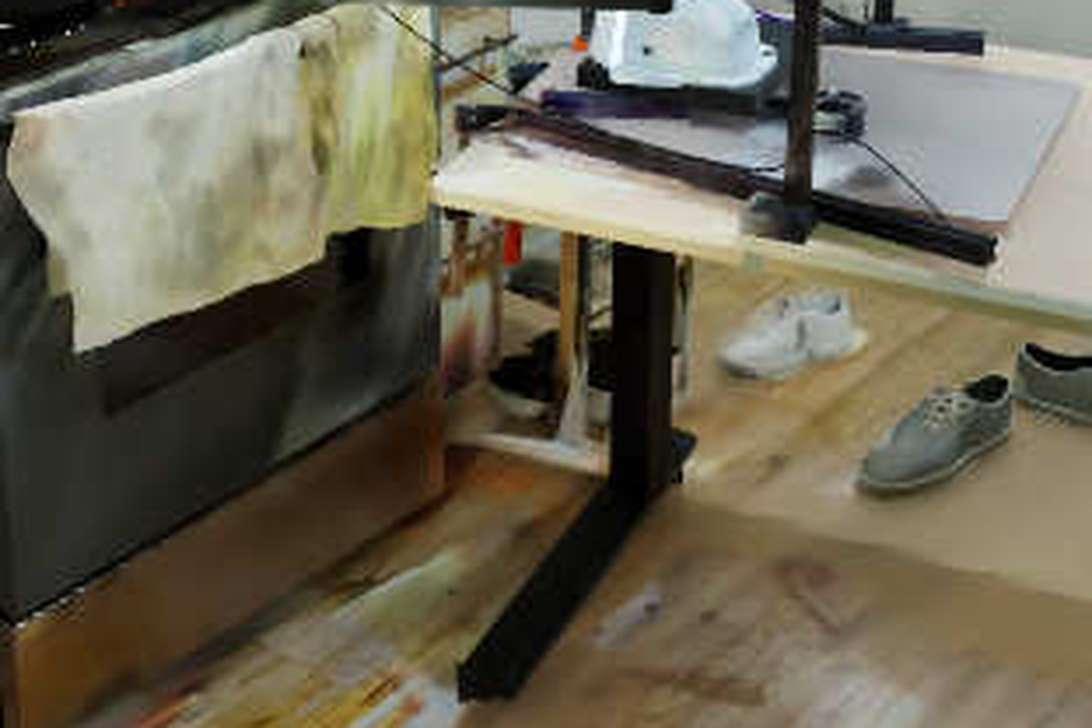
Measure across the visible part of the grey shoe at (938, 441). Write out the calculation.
Physical size ≈ 12.1 cm
Edges: (915, 406), (961, 475)
Apparent size = sqrt((961 - 915)^2 + (475 - 406)^2) = 83 px
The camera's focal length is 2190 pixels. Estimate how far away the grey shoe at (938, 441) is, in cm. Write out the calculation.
Distance from the camera = focal length * physical size / apparent size = 2190 * 12.1 / 83 = 319.3 cm
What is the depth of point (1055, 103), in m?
2.58
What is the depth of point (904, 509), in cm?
312.9
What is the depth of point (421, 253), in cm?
292.9
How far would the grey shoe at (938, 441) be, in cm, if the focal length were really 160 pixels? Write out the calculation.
Distance from the camera = focal length * physical size / apparent size = 160 * 12.1 / 83 = 23.3 cm
